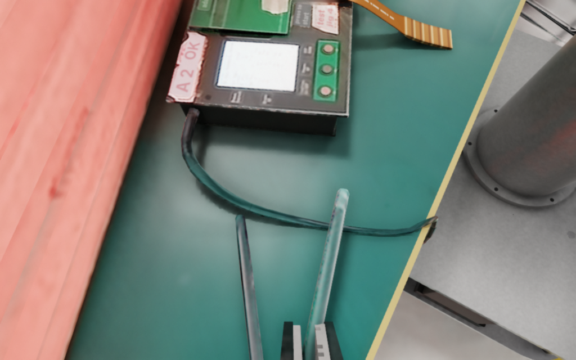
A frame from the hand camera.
Measured against the claw, the dark cable at x=219, y=192 lies left.
Depth-wise, along the approach, the dark cable at x=219, y=192 lies in front of the fingers by 51 millimetres.
